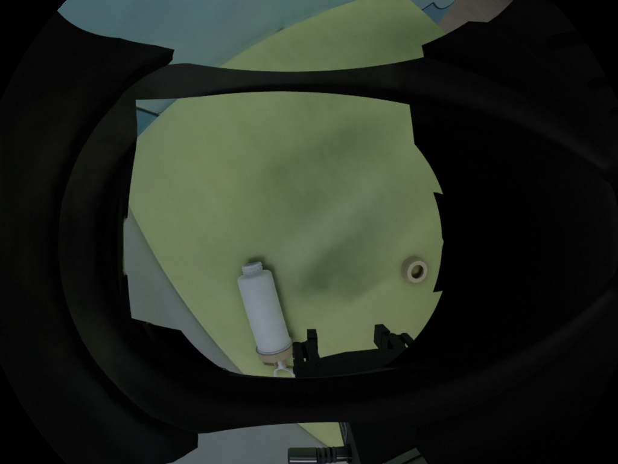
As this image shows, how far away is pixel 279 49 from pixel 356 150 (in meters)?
0.190

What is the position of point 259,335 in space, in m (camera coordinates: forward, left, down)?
(0.251, 0.059, 0.123)

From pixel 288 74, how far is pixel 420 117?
10mm

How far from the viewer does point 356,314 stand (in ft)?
0.958

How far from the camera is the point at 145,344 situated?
14 millimetres

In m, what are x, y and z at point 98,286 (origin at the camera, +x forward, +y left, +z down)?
(0.014, 0.018, 0.005)

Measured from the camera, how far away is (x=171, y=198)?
0.923ft

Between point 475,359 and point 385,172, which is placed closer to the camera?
point 475,359

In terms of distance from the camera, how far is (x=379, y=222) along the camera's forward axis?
280 millimetres

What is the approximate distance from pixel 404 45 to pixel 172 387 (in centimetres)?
41.3

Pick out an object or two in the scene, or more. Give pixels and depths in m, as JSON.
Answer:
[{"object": "beige coupler ring", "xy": [407, 262], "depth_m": 0.277}, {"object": "white cylinder", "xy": [260, 283], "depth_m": 0.249}]

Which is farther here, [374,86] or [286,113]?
[286,113]

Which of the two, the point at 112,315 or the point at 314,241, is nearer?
the point at 112,315

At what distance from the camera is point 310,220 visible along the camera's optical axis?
0.922ft

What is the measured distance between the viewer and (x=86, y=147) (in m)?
0.011

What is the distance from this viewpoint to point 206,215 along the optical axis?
28.3cm

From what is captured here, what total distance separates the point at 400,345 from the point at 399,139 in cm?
24.3

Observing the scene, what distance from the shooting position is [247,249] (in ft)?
0.939
